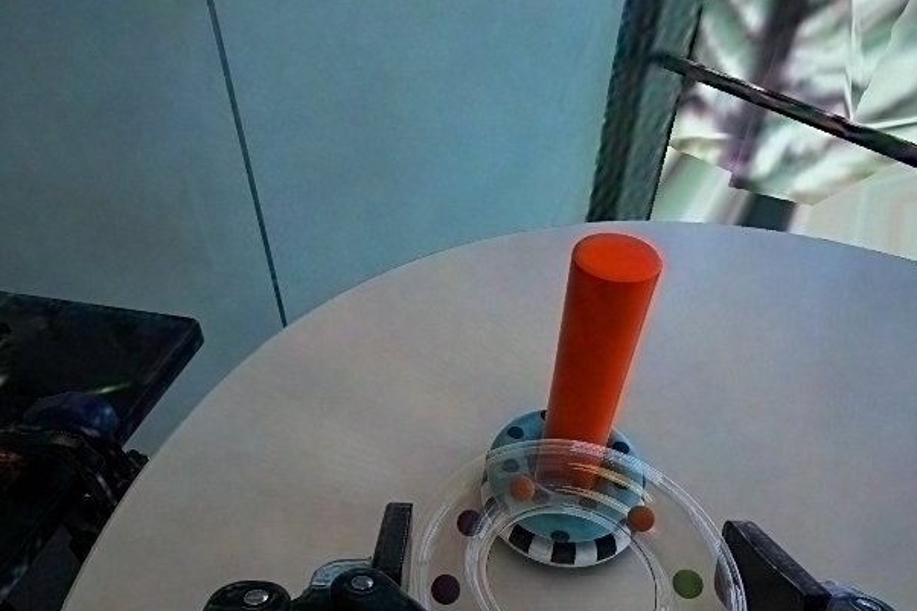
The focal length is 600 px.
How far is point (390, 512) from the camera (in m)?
0.149
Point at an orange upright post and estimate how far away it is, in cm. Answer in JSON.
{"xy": [585, 364], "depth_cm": 29.7}
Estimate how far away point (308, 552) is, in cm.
38.0
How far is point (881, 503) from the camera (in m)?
0.411
